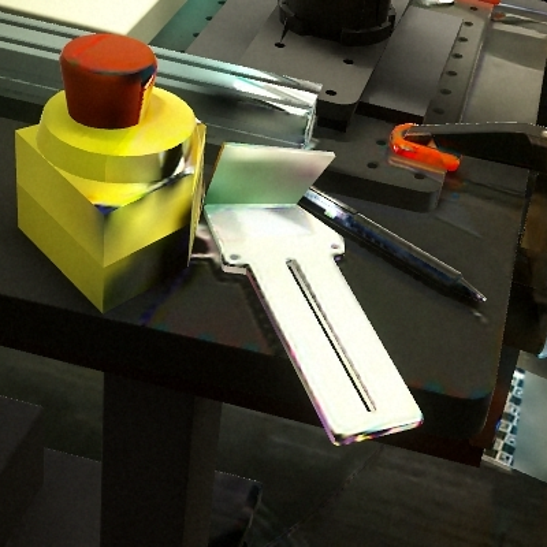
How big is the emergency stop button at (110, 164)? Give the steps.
Physical size ≈ 11.9 cm
Edge pixels: (110, 34), (110, 310)
Size in the image = 310 - 34 = 276 px
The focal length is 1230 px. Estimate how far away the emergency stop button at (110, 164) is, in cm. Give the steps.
Depth = focal length · physical size / size in the image = 1230 · 11.9 / 276 = 53.0 cm
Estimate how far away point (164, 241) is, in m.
0.55
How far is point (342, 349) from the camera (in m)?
0.54
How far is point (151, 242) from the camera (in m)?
0.54
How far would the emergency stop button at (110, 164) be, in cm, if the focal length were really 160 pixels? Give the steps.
Depth = focal length · physical size / size in the image = 160 · 11.9 / 276 = 6.9 cm
